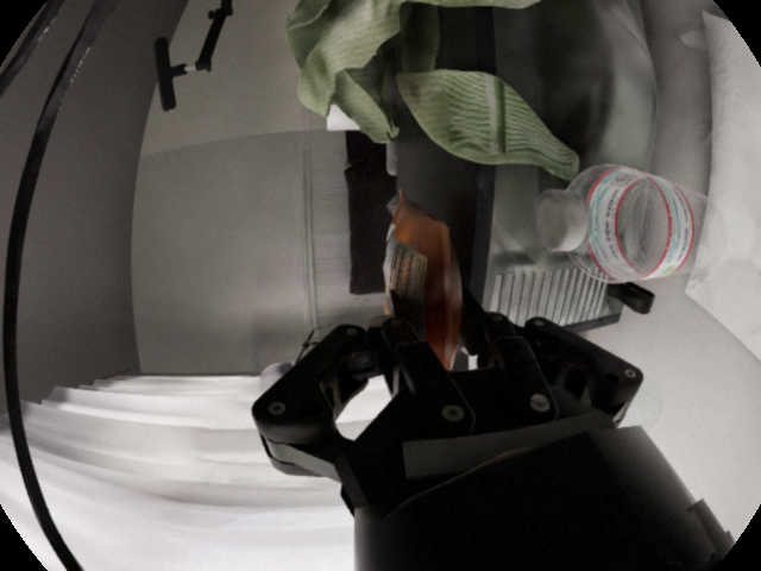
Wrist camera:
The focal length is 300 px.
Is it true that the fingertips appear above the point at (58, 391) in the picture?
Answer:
yes
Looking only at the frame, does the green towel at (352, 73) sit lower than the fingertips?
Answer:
no
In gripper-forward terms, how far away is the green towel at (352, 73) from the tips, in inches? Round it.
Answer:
1 inch
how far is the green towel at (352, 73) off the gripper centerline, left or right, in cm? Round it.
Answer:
left: 4 centimetres
